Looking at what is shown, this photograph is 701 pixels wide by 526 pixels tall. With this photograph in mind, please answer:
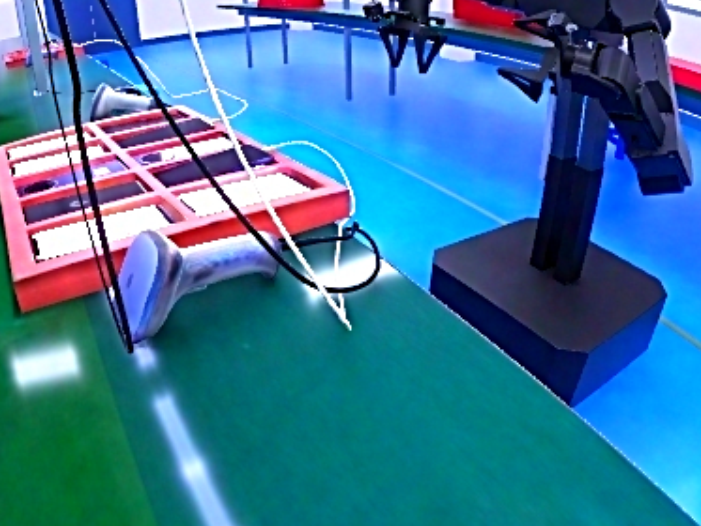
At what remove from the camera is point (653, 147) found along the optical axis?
33.96 inches

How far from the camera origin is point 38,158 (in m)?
0.803

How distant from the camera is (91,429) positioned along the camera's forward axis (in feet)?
1.161

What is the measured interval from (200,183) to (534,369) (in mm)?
1058

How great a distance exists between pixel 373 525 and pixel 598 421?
133.9cm

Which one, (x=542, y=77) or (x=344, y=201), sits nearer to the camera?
(x=344, y=201)

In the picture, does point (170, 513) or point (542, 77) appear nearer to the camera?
point (170, 513)

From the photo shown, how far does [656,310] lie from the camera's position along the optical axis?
1531mm

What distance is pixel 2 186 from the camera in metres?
0.674

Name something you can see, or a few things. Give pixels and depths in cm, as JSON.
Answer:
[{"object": "red compartment tray", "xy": [46, 278], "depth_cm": 47.3}]

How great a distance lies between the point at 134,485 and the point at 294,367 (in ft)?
0.529

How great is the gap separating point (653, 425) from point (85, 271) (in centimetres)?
153.5

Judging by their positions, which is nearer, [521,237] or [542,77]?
[542,77]

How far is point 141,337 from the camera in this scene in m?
0.438

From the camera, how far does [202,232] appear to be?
0.559 m

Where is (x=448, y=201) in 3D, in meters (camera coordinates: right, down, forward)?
(0.484, -0.294, 2.667)

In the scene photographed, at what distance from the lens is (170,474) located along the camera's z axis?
0.328 m

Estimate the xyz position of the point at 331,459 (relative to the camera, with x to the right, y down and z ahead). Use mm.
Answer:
(-9, 131, 353)
